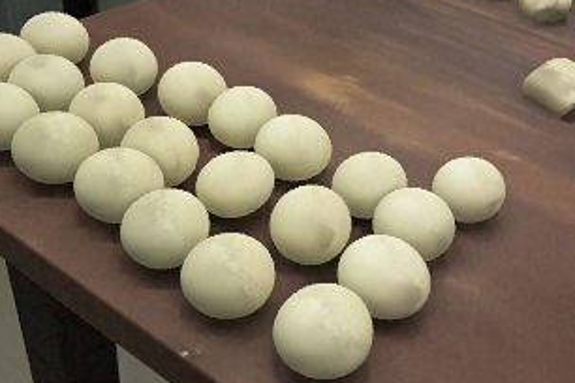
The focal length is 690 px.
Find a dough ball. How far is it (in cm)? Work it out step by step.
Pixel: (247, 273)
Endpoints: (180, 275), (274, 275)
Apparent size = 274 - 180 = 94 px
Real size ≈ 5.6 cm
Depth = focal length * real size / apparent size = 690 * 5.6 / 94 = 41.1 cm
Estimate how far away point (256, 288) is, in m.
0.412
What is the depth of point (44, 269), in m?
0.456
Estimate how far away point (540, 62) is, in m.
0.785
